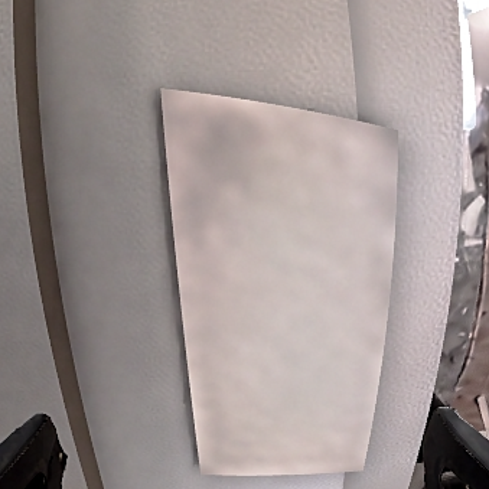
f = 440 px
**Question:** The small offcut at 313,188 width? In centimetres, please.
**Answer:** Around 7.3cm.

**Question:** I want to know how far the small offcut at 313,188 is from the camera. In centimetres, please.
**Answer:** Around 13.5cm.

